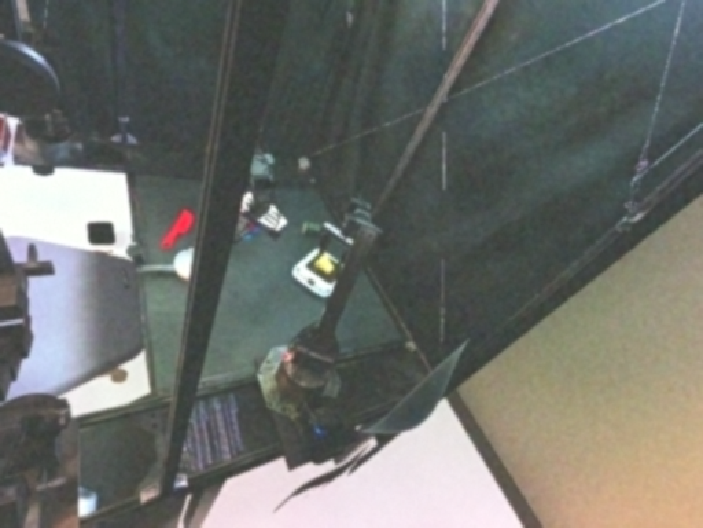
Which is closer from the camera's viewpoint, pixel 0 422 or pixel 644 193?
pixel 0 422

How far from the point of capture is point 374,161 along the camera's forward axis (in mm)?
1273

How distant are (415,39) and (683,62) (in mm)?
709

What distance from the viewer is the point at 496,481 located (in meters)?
1.77

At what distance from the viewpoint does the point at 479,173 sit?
35.93 inches

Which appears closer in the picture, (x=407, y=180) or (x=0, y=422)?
(x=0, y=422)

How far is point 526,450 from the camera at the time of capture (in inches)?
64.45

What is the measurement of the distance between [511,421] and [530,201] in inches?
52.53

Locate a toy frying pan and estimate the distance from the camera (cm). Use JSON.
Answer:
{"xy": [175, 267], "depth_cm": 96.2}

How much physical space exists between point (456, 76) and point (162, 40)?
940 mm

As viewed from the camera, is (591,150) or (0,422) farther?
(591,150)

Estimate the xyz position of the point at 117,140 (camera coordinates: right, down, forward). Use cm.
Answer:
(-86.0, -45.1, 125.5)

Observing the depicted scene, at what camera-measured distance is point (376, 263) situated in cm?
129.4

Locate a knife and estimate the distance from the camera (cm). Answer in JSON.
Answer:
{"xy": [186, 219], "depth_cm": 114.2}

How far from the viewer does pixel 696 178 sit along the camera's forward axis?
576 millimetres

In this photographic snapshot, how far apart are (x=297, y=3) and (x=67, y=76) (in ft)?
2.66

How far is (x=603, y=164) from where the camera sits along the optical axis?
683 mm

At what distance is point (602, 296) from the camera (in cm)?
134.5

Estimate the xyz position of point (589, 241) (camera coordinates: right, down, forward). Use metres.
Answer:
(0.496, -0.047, 0.711)
